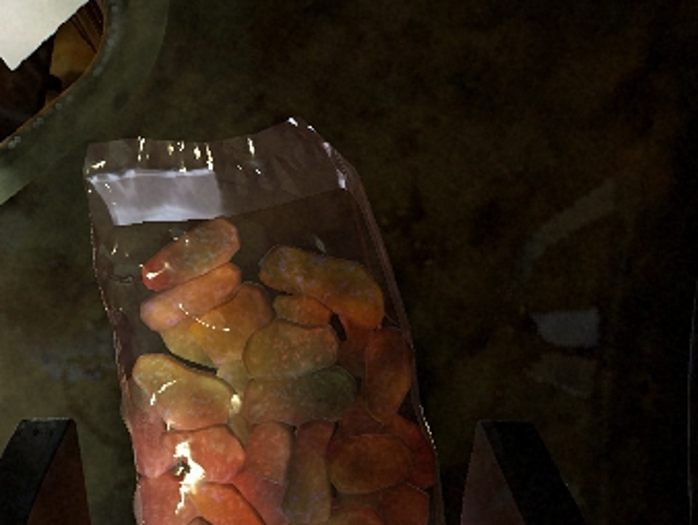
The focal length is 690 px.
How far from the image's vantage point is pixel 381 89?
8.06 inches

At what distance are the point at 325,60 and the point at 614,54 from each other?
0.084 metres

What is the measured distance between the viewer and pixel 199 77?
0.651ft

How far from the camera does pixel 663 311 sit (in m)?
0.210

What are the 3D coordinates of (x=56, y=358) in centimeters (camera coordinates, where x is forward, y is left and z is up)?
(18.7, 8.2, -2.7)

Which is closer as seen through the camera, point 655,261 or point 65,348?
point 65,348

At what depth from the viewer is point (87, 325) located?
0.189 metres

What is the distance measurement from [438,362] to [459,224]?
1.57 inches

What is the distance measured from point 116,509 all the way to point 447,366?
0.330 ft

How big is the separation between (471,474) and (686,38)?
176 millimetres

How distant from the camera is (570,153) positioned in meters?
0.210

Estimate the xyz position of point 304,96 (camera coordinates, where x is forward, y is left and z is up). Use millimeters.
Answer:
(202, 13, 48)

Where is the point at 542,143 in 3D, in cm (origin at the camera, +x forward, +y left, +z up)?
(20.9, -5.5, 3.4)

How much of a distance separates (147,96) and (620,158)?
0.452 feet

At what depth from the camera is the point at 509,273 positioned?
8.07 inches

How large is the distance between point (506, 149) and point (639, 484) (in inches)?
3.98

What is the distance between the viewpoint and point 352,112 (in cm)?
20.3

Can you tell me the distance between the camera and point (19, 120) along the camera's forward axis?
956 millimetres

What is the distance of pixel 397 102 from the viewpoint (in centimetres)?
20.5
